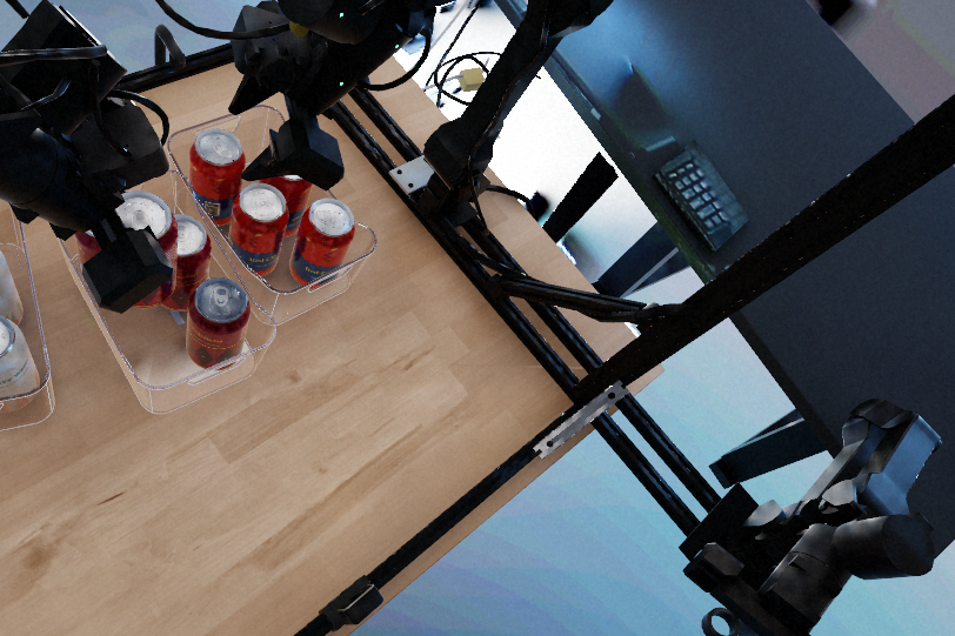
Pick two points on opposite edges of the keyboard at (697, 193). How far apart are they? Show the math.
Physical size ≈ 16.6 cm
Opposite edges: (672, 158), (730, 237)
Size in the image = √((730 - 672)² + (237 - 158)²) = 98 px
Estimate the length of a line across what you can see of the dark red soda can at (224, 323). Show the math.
Physical size ≈ 6.5 cm
Opposite edges: (187, 321), (247, 325)
Size in the image = √((247 - 187)² + (325 - 321)²) = 60 px
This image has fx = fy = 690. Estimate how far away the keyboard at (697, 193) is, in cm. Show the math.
Distance from the camera = focal length · physical size / size in the image = 690 · 16.6 / 98 = 116.9 cm
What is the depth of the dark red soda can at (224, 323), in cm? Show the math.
Distance from the camera = focal length · physical size / size in the image = 690 · 6.5 / 60 = 74.8 cm
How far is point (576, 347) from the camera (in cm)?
97.5
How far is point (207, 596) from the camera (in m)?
0.724
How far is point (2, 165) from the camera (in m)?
0.447
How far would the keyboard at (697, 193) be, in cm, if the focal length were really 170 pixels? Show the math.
Distance from the camera = focal length · physical size / size in the image = 170 · 16.6 / 98 = 28.8 cm
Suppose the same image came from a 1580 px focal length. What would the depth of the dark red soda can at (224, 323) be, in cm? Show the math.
Distance from the camera = focal length · physical size / size in the image = 1580 · 6.5 / 60 = 171.2 cm
